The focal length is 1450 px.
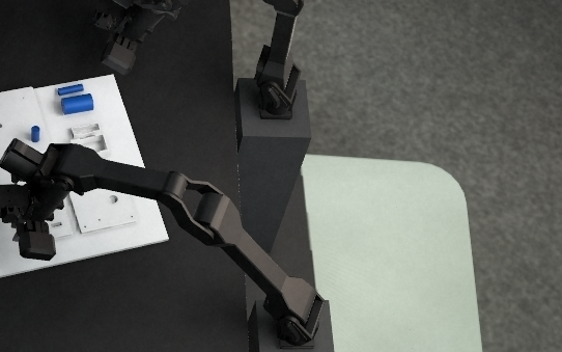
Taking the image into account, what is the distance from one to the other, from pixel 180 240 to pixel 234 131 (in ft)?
0.90

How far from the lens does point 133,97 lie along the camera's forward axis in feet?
9.46

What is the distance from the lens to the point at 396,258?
11.098 ft

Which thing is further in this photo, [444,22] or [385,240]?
[444,22]

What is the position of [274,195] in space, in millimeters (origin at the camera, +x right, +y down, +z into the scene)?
(-14, 42, 3102)

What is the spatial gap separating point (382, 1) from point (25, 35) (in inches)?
60.83

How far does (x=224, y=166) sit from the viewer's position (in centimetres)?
283.8

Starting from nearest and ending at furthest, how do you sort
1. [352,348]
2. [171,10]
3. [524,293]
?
[171,10] → [352,348] → [524,293]

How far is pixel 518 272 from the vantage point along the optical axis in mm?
3823

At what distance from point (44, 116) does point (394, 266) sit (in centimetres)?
96.8

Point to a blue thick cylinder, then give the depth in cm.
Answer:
[68,104], 280.2 cm

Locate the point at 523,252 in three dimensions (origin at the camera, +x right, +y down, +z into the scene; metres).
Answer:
(0.641, 0.203, 3.856)

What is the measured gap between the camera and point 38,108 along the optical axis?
2.81m

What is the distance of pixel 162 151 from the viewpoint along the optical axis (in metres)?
2.83

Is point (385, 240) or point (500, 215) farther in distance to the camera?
point (500, 215)

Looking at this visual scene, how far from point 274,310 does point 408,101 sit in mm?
1594

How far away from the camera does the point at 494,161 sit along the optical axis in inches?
157.13

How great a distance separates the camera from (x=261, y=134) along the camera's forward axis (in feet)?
9.49
